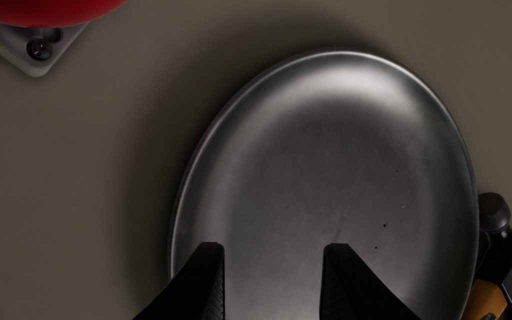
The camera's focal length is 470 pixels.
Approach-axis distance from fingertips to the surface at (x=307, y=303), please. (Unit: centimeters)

10.3 cm from the fingertips.

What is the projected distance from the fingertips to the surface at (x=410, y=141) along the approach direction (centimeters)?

Roughly 16.5 cm.

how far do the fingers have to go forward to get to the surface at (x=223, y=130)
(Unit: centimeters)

9.8 cm or so.

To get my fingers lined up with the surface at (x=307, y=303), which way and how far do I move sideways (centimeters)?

2.1 cm right, more or less.

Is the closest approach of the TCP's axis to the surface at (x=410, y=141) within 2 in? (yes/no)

no

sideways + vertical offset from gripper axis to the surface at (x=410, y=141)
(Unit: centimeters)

You'd move 8.5 cm right and 2.2 cm down.

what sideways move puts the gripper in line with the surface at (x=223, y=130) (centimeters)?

Around 2.1 cm left.

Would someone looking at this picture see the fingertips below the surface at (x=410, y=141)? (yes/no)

Yes.

